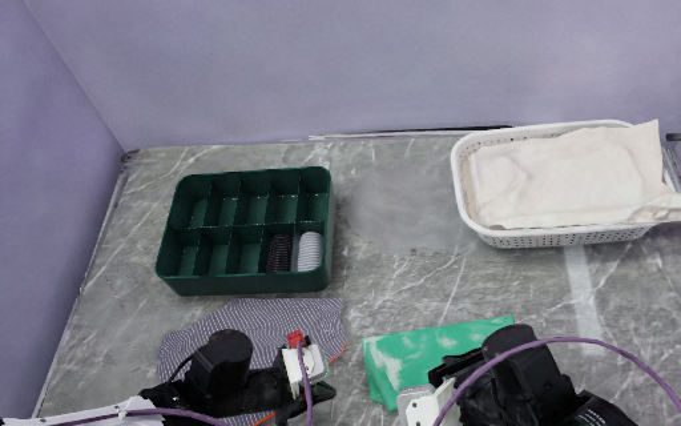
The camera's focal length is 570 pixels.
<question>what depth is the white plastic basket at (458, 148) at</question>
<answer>42.6 in</answer>
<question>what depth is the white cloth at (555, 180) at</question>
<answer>39.7 in</answer>
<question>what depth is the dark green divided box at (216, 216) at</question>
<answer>45.2 in</answer>
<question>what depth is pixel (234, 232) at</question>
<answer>42.2 in</answer>
